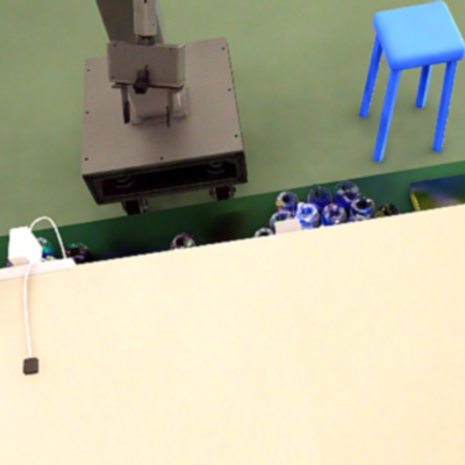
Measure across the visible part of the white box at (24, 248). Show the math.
True span ~ 5.1 cm
Edge pixels: (24, 226), (24, 264)
Apparent span = 264 - 226 = 38 px
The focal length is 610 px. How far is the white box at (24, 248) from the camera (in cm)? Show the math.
Depth = focal length * true span / apparent span = 610 * 5.1 / 38 = 81.9 cm
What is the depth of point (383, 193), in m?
1.346
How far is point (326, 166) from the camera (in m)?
2.326
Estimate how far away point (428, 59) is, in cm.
190.7
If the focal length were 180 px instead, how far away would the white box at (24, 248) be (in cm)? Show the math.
Depth = focal length * true span / apparent span = 180 * 5.1 / 38 = 24.2 cm
